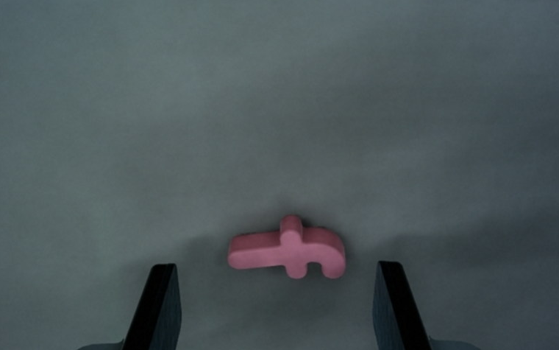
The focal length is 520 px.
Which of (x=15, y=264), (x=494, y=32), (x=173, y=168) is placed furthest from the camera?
(x=15, y=264)

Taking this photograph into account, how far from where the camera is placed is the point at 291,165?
143 mm

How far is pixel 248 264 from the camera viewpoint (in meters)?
0.150

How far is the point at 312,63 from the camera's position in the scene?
12.8cm

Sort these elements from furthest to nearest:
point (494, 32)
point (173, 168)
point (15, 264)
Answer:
point (15, 264), point (173, 168), point (494, 32)

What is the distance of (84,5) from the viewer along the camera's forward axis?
0.401 ft

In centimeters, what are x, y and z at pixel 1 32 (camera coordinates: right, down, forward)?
(-6.8, -3.5, 12.6)

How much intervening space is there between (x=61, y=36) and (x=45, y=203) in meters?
0.052

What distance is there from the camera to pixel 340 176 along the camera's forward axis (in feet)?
0.475

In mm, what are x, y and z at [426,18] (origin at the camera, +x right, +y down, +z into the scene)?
(35, -37, 122)

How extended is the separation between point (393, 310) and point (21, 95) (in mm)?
108

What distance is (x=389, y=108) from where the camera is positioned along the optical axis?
134mm

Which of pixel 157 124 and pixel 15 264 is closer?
pixel 157 124

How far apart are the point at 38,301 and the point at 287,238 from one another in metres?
0.092

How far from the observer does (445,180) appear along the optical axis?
0.144m

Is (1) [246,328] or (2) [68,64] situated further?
(1) [246,328]

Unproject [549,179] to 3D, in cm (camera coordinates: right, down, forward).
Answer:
(7.5, 0.1, 14.3)

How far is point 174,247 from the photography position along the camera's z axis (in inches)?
6.28

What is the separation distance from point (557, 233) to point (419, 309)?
0.158 ft

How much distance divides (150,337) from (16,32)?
0.080m

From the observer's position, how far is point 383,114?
13.5cm

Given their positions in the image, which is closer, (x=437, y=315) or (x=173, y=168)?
(x=173, y=168)

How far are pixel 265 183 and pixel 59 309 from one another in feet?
0.288
